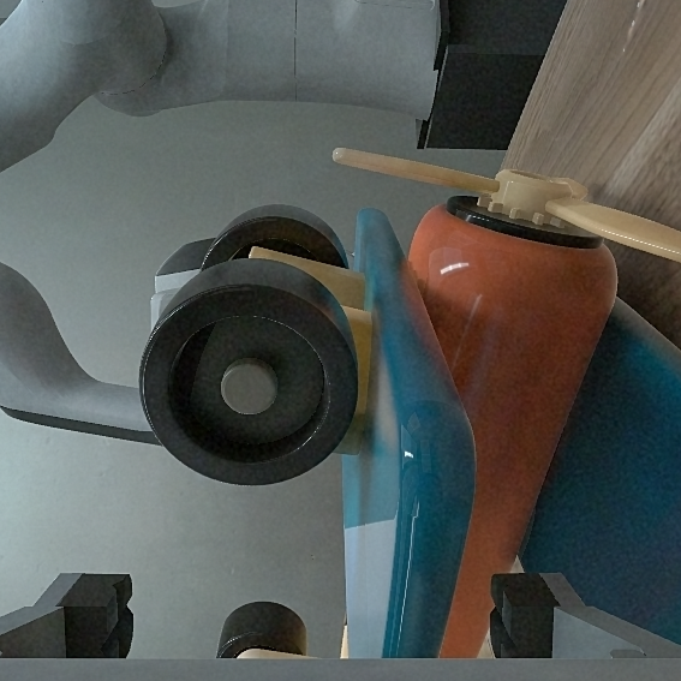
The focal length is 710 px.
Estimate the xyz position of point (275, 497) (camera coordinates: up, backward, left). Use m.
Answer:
(-0.237, -1.074, 0.098)

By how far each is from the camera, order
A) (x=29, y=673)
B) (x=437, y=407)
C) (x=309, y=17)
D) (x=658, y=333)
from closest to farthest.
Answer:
1. (x=29, y=673)
2. (x=437, y=407)
3. (x=658, y=333)
4. (x=309, y=17)

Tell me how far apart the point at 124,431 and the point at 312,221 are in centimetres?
37.2

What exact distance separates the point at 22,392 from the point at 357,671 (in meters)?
0.560

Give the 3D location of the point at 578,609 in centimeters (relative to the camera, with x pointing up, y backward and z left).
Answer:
(-5.1, -13.7, -4.5)

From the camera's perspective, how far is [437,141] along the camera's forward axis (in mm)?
773

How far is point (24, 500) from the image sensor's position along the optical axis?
1.065 m

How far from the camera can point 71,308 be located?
3.875 ft

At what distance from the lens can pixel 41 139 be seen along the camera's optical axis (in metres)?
0.729

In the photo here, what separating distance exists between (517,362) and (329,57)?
0.562 m

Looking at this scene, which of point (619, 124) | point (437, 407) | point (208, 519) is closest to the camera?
point (437, 407)

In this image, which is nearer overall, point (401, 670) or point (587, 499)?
point (401, 670)

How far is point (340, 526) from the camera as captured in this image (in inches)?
41.74

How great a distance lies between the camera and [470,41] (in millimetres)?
661

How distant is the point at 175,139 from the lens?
4.291 feet

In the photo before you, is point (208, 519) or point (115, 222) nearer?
point (208, 519)

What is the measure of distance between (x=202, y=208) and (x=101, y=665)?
3.956 ft

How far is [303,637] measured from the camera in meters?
0.319

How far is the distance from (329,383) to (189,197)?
44.81 inches

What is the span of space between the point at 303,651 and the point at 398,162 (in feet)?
0.705

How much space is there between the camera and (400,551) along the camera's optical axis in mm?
134

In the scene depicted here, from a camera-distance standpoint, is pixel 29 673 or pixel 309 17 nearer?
pixel 29 673

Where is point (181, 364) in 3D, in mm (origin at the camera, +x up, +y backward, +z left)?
(-7, -195, 44)
